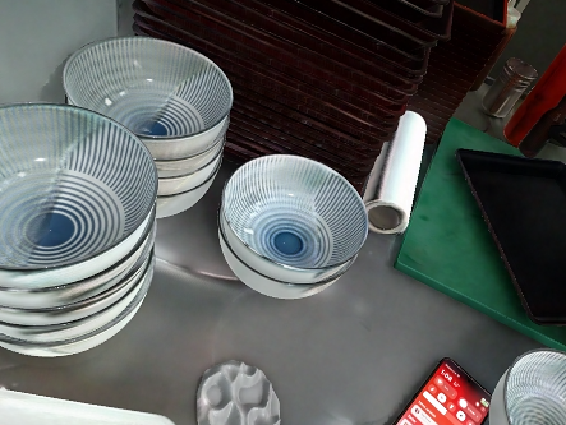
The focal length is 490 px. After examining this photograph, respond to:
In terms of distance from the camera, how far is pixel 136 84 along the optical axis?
0.559 metres

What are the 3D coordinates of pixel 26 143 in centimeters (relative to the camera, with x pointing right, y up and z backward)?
(-20.6, 5.5, -41.6)

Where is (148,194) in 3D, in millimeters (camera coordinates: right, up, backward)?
(-103, 13, -389)

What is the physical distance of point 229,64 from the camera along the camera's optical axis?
0.548 metres

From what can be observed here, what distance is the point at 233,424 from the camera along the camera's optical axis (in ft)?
1.493

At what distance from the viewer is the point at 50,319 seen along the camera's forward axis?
36.6 cm

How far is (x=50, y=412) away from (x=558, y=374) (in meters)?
0.499

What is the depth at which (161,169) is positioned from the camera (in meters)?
0.480

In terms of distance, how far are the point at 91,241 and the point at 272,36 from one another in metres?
0.272

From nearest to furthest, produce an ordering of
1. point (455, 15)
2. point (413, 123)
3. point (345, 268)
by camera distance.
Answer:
1. point (345, 268)
2. point (455, 15)
3. point (413, 123)

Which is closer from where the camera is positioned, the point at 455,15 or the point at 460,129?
the point at 455,15

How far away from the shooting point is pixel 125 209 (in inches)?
16.33

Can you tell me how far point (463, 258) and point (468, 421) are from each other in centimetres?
22.4

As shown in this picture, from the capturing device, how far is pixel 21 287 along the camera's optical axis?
333mm

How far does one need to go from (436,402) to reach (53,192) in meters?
0.429

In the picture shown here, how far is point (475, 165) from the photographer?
782 millimetres

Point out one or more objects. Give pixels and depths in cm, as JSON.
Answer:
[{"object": "crumpled aluminium foil", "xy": [245, 410], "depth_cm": 46.2}, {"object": "black tray", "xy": [552, 263], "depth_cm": 67.9}, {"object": "bottle", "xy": [533, 148], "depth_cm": 72.6}]

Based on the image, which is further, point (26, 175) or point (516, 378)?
point (516, 378)
